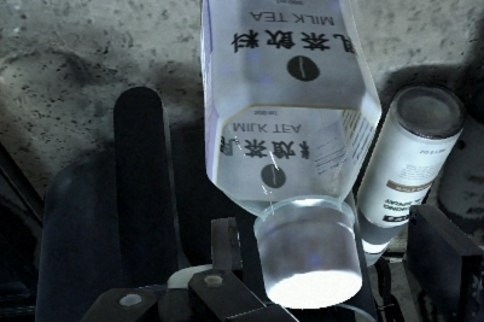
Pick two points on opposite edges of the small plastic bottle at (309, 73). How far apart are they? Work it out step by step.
Physical size ≈ 6.0 cm
Opposite edges: (202, 80), (369, 70)
Size in pixels = √((369 − 202)² + (80 − 70)²) = 167 px
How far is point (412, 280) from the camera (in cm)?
56.1
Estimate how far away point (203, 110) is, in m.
0.408
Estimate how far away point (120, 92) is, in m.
0.386
